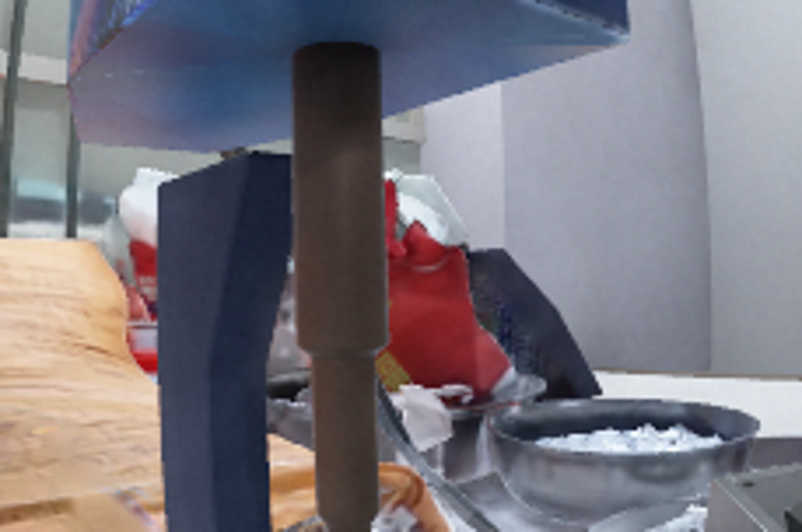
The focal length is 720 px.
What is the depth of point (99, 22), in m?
0.145
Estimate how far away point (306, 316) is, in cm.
14.5
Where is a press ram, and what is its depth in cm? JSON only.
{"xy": [348, 390], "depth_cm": 14.3}
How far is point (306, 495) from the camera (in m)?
0.446
